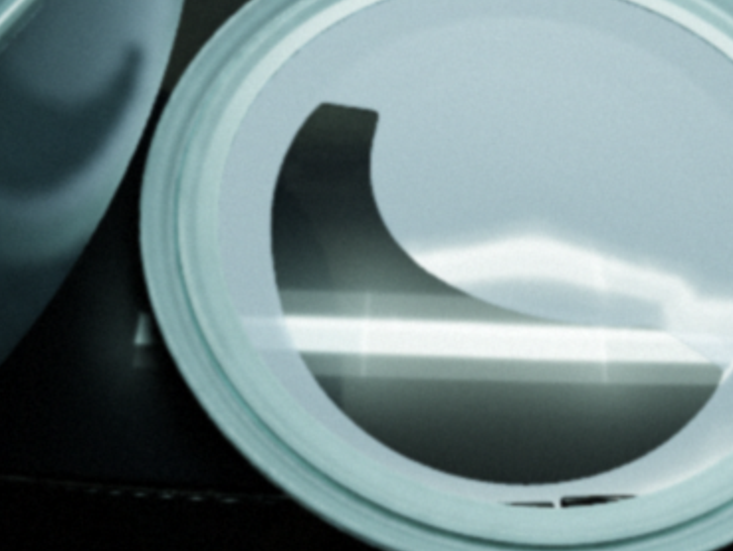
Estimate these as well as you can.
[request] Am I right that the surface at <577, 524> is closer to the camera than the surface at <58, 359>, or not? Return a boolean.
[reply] True
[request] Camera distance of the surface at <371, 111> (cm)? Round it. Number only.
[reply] 23
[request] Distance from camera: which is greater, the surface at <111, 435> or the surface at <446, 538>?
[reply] surface at <111, 435>
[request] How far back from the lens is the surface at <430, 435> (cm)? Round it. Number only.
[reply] 18
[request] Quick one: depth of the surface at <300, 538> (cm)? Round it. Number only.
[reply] 17
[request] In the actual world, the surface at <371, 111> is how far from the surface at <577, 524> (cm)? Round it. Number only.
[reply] 14
